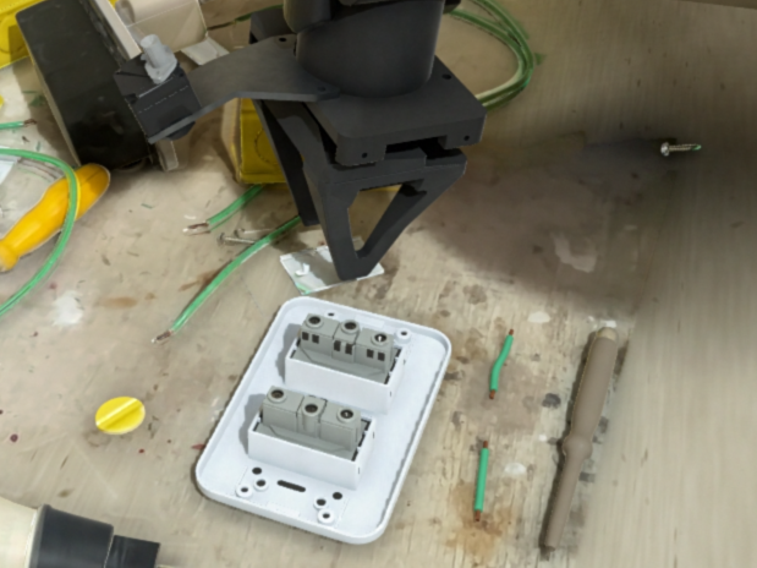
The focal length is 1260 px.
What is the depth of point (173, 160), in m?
0.658
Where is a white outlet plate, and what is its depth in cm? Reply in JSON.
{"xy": [341, 372], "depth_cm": 52.5}
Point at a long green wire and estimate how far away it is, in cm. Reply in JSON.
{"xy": [64, 238], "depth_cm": 60.8}
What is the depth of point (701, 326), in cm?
56.5
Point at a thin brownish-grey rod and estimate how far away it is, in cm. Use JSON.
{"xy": [581, 444], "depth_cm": 50.3}
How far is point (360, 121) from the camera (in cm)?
49.1
